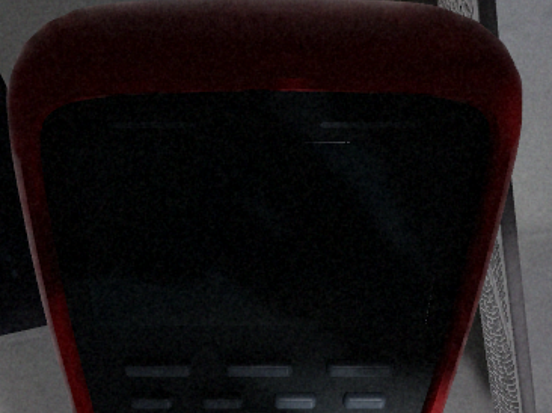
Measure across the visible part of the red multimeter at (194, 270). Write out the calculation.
Physical size ~ 8.5 cm
Opposite edges: (34, 270), (486, 270)
Size in the image = 486 - 34 = 452 px
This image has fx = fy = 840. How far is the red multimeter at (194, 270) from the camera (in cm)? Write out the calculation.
Distance = focal length * physical size / size in the image = 840 * 8.5 / 452 = 15.8 cm
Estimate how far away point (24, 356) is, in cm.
43.9
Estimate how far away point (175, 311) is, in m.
0.167
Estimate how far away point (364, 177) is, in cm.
14.8
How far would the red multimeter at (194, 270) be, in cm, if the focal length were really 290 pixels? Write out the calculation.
Distance = focal length * physical size / size in the image = 290 * 8.5 / 452 = 5.5 cm
